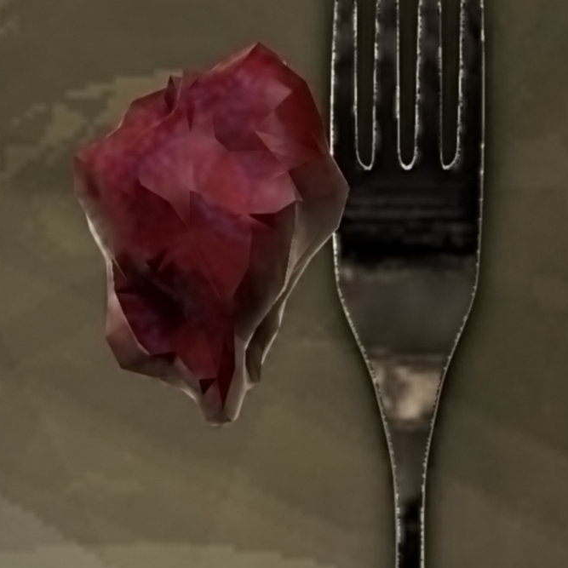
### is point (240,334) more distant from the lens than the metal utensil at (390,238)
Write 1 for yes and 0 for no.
0

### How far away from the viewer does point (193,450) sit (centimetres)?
16.3 cm

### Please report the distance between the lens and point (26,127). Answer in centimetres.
16.1 cm

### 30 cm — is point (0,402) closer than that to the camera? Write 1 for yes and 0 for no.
1

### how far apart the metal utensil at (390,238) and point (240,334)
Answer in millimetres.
96 mm

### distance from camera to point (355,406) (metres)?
0.160 m

